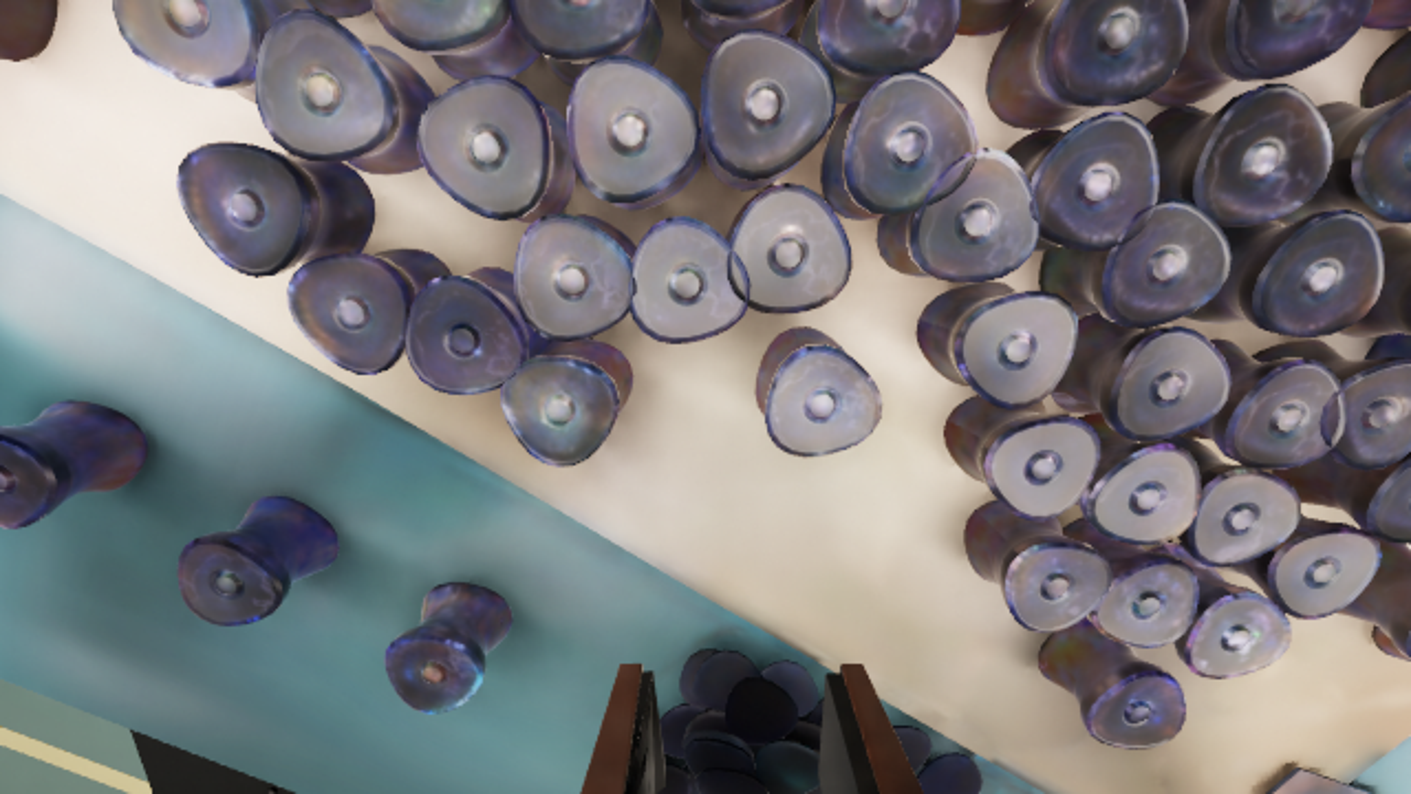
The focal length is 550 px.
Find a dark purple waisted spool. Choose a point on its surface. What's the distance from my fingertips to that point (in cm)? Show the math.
Where the fingertips would meet: at (740, 722), depth ≈ 10.7 cm
Dark purple waisted spool: at (270, 552), depth ≈ 12.5 cm
Forward = object depth − fingertip depth = 12.5 − 10.7 = 1.8 cm
Right of the fingertips ≈ -10.5 cm
Down from the fingertips ≈ -2.8 cm
Total distance = √(forward² + right² + down²) = √(1.8² + (-10.5)² + (-2.8)²) = 11.0 cm
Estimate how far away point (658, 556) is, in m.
0.141
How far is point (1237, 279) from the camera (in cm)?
10.7
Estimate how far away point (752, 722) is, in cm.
14.9
